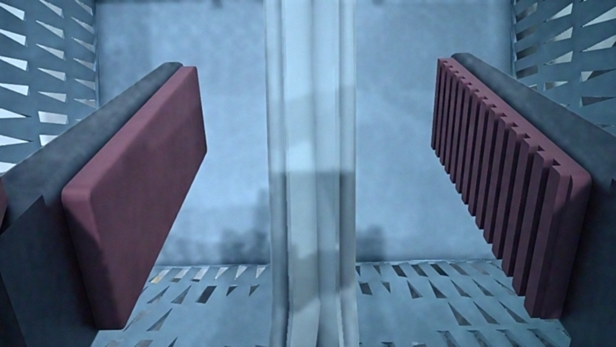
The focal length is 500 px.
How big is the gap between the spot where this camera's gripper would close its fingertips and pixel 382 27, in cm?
31.0

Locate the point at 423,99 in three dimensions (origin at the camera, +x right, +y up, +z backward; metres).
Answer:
(0.092, 0.059, -0.400)

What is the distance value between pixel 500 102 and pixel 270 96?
41 mm

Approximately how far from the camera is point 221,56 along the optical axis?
39.8 centimetres

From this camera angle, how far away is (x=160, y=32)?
397mm

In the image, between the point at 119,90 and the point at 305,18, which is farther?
the point at 119,90

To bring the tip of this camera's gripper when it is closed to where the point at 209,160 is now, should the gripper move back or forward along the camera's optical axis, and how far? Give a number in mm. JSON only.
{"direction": "forward", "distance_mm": 294}

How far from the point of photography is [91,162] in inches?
2.33

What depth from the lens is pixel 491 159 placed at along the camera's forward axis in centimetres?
7.4

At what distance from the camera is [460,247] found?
1.330ft

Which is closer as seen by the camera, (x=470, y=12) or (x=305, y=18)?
(x=305, y=18)

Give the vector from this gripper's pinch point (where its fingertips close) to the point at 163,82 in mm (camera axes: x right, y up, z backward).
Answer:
(-28, 1, 18)

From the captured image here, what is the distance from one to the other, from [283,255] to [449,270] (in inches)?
12.31

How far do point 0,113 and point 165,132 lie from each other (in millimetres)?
399

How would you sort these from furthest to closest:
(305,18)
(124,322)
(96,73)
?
1. (96,73)
2. (305,18)
3. (124,322)

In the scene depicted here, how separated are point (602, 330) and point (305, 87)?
0.060 meters

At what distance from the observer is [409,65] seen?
0.398 m

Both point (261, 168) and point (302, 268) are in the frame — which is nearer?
point (302, 268)

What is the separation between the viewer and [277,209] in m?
0.094

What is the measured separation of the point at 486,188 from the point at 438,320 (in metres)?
0.235

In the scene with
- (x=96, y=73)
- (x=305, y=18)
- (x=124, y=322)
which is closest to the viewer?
(x=124, y=322)

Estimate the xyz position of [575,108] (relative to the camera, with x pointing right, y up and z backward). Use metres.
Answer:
(0.168, 0.041, -0.314)

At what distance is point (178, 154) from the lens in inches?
3.43

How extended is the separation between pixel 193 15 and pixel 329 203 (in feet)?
1.131

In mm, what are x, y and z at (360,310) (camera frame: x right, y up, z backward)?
(32, -84, -308)

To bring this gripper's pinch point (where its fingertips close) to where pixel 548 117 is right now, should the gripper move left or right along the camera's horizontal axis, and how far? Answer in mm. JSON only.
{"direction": "right", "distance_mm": 30}

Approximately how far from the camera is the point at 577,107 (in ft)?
1.023
